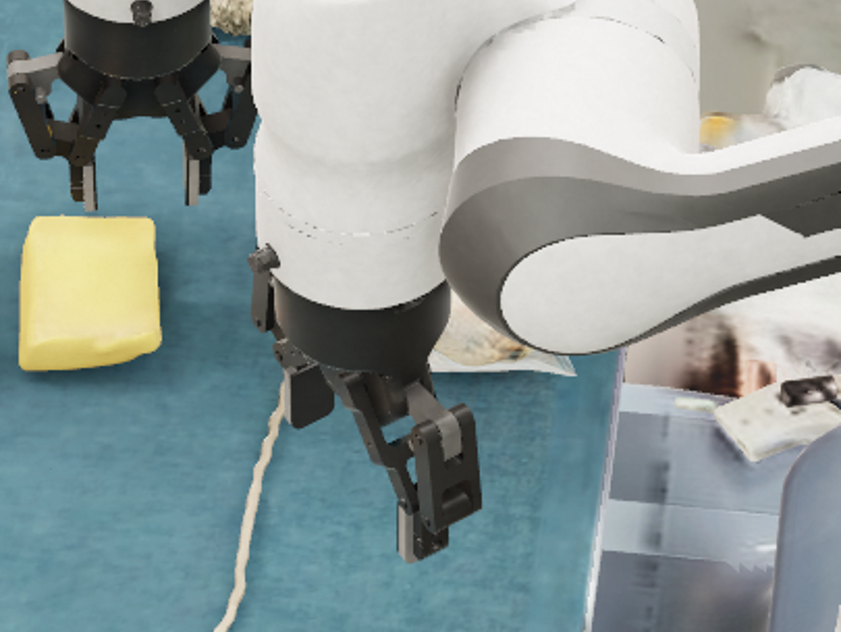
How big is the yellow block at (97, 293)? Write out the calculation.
True span ≈ 7.5 cm
Edge pixels: (21, 293), (157, 293)
Span in pixels = 157 - 21 = 136 px
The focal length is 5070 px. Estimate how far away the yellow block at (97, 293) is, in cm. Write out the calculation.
Depth = focal length * true span / span in pixels = 5070 * 7.5 / 136 = 279.6 cm
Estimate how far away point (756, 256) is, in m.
1.945
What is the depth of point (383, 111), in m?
2.005
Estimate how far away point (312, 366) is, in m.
2.237
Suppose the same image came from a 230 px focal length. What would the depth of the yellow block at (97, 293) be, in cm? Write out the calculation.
Depth = focal length * true span / span in pixels = 230 * 7.5 / 136 = 12.7 cm
